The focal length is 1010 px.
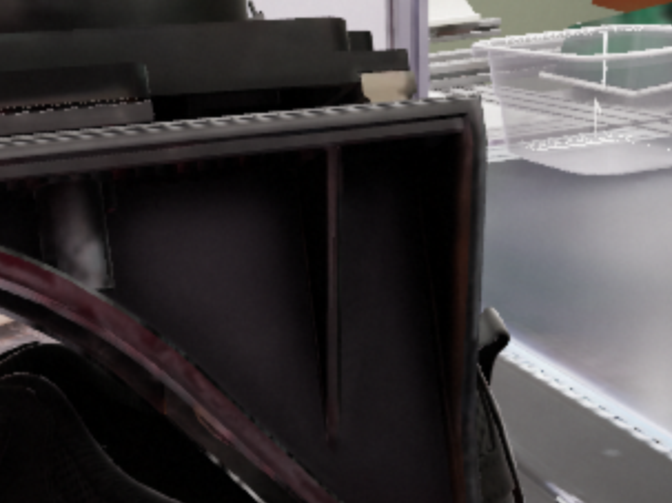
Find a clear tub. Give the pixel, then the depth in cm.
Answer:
(588,127), 82.2 cm

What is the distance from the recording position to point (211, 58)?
153mm

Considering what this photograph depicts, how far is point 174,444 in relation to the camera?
235 millimetres

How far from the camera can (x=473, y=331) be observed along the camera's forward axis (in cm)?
16.4

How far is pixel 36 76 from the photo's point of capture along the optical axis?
13.6cm

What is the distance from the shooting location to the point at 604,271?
61.3 centimetres

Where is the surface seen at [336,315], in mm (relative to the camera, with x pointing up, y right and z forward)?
(-10, 0, 158)

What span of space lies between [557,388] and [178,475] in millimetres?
250

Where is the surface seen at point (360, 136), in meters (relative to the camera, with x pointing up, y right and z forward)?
(0.017, 0.003, 0.151)

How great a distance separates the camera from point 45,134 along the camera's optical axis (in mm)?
136

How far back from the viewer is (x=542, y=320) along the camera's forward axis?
0.54m

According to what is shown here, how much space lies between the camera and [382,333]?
0.557ft
